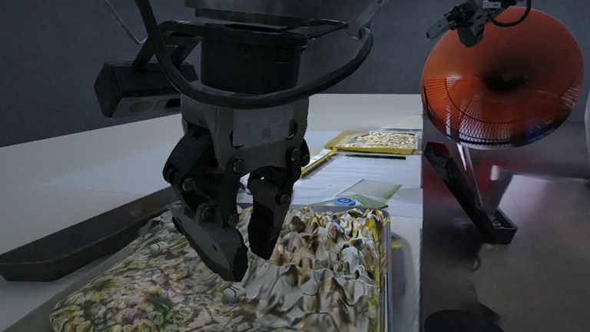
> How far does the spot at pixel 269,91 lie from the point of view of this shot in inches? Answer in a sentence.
The z-distance from the camera to the spot at pixel 269,91 is 8.9 inches.
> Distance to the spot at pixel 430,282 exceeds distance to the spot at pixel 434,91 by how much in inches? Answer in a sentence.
Measured from the camera, the spot at pixel 430,282 sits behind the spot at pixel 434,91 by 21.8 inches.
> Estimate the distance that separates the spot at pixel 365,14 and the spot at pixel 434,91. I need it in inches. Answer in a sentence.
Measured in 3D, the distance from the spot at pixel 365,14 to the spot at pixel 434,91 is 42.8 inches.
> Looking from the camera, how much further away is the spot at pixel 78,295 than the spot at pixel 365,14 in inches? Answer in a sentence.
From the camera, the spot at pixel 78,295 is more distant than the spot at pixel 365,14 by 2.7 inches.
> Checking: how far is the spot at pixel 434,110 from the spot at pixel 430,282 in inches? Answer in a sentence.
The 3D distance between the spot at pixel 434,110 and the spot at pixel 430,282 comes to 34.3 inches.
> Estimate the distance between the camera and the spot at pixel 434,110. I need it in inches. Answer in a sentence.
The depth of the spot at pixel 434,110 is 50.2 inches.
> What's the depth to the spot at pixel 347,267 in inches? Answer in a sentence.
By my estimate, the spot at pixel 347,267 is 13.6 inches from the camera.
